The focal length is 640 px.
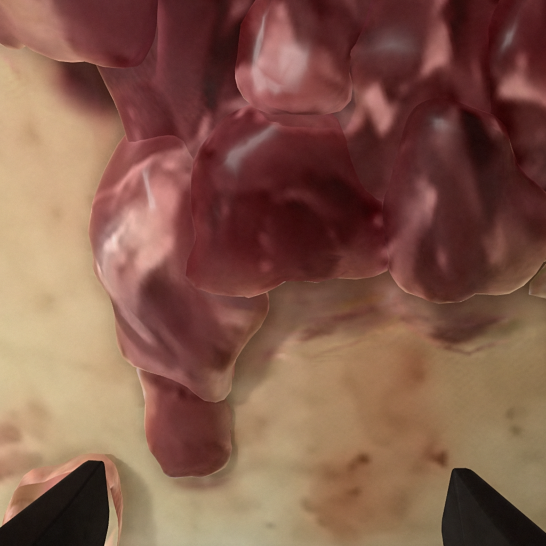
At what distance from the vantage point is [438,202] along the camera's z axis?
14.0cm

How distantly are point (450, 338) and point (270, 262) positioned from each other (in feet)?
0.249

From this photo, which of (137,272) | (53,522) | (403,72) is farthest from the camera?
(137,272)

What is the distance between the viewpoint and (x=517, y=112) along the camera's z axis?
0.134m

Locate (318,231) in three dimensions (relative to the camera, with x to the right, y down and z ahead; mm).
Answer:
(10, -9, 147)

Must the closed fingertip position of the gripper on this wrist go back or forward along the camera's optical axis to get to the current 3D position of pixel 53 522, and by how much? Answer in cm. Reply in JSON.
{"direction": "back", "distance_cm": 2.5}

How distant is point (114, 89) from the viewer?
154mm

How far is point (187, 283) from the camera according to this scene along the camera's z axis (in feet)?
0.527

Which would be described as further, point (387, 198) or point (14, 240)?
point (14, 240)

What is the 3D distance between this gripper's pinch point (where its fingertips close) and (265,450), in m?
0.105

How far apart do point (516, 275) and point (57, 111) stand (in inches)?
4.95

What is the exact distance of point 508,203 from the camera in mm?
140

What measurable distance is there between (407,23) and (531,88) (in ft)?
0.094

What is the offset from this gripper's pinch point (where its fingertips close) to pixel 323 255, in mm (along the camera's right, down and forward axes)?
(12, -42, 37)

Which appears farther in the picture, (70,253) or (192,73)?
(70,253)

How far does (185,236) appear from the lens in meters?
0.153

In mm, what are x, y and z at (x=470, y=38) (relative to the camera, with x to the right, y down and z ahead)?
(40, -48, 131)

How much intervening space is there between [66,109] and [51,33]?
0.121ft

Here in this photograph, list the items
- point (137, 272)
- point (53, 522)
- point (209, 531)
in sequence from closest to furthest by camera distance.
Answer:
point (53, 522) → point (137, 272) → point (209, 531)

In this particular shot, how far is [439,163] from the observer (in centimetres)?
13.3

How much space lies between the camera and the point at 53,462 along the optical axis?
0.721ft

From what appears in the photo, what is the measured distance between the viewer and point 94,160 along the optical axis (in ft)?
0.579

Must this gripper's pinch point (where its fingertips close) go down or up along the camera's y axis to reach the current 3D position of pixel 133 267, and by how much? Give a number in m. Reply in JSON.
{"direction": "up", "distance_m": 0.039}

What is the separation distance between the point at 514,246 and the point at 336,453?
9.9 centimetres

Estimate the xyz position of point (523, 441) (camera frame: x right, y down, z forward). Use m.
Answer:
(0.082, 0.055, 0.209)

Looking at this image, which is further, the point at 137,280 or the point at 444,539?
the point at 137,280
